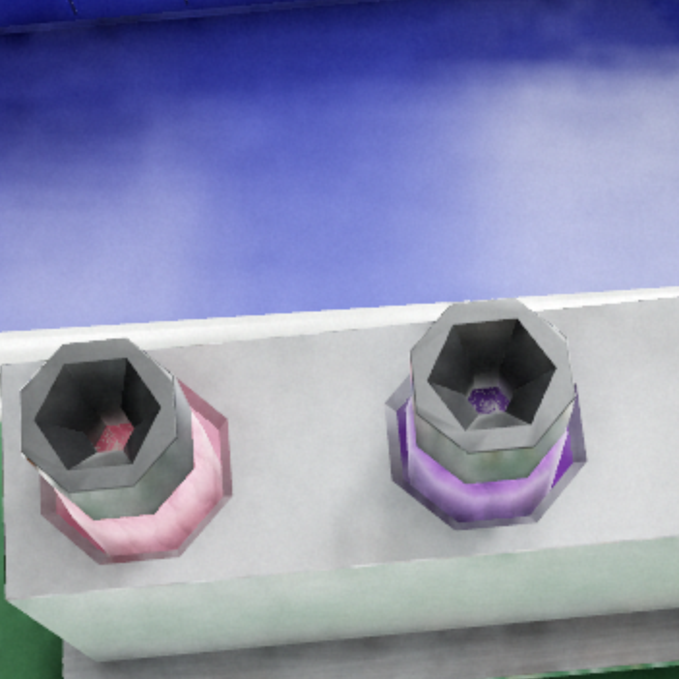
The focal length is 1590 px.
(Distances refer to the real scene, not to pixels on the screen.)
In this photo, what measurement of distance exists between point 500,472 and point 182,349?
63 mm

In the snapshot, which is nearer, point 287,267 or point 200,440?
point 200,440

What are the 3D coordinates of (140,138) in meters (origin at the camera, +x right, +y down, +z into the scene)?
(-0.074, -0.075, 0.592)

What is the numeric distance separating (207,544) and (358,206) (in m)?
0.324

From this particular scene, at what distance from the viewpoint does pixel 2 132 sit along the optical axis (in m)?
0.596

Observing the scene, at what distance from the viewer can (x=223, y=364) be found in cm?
27.7

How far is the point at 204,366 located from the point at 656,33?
36.7 centimetres

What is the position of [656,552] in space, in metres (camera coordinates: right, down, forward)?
(0.055, 0.037, 0.274)

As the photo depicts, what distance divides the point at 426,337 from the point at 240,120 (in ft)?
1.189

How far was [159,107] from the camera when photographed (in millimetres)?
596

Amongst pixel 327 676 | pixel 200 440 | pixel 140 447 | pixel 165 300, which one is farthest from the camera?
pixel 165 300

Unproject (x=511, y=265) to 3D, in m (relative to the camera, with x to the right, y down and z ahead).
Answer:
(0.061, -0.026, 0.568)

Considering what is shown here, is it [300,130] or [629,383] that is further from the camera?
[300,130]

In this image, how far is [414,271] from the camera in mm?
569

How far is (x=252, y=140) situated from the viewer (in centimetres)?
59.0

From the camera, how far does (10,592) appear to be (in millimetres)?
266

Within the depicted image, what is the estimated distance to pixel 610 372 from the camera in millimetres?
273

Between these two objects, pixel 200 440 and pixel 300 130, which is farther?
pixel 300 130

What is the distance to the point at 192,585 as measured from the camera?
267 mm

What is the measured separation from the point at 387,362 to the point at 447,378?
3.2cm

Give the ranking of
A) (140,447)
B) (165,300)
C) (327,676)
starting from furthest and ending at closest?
(165,300)
(327,676)
(140,447)

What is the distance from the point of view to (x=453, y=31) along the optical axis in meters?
0.600

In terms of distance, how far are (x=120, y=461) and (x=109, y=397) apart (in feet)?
0.042
